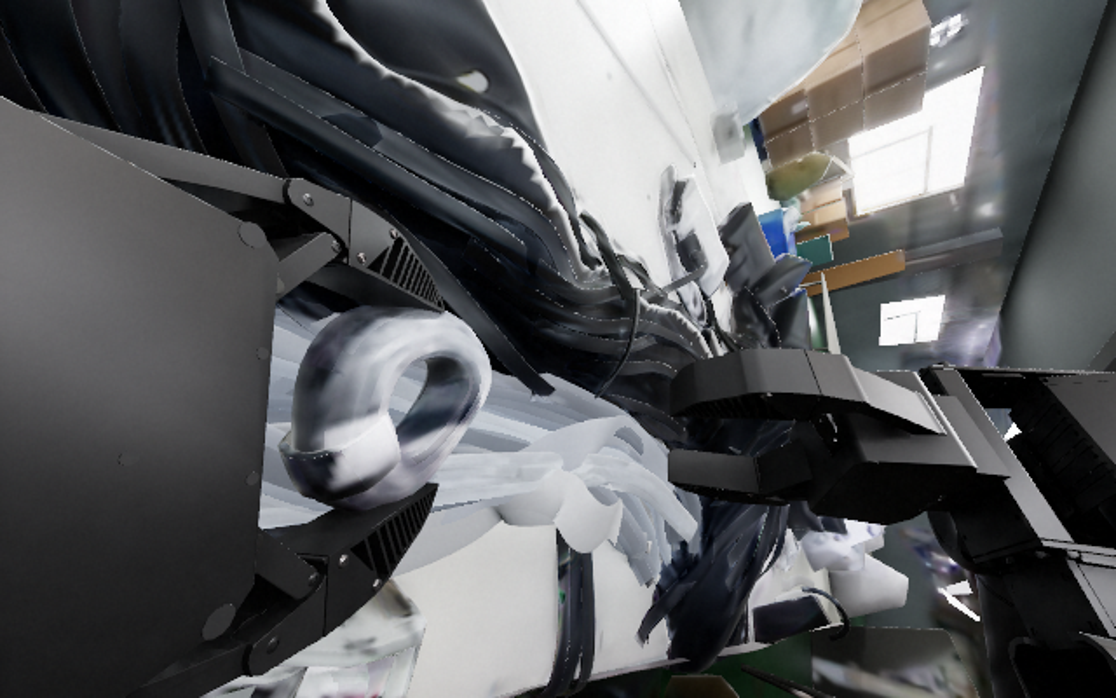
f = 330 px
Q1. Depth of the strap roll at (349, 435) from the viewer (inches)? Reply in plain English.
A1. The camera sees the strap roll at (349, 435) at a depth of 4.7 in.

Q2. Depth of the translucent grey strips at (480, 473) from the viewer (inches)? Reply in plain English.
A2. The camera sees the translucent grey strips at (480, 473) at a depth of 11.6 in.

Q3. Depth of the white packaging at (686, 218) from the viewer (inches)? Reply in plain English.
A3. The camera sees the white packaging at (686, 218) at a depth of 31.8 in.

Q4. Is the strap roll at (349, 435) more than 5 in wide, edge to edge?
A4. no

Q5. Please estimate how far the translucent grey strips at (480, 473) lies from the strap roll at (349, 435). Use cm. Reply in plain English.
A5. Between the translucent grey strips at (480, 473) and the strap roll at (349, 435), the distance is 19.5 cm.

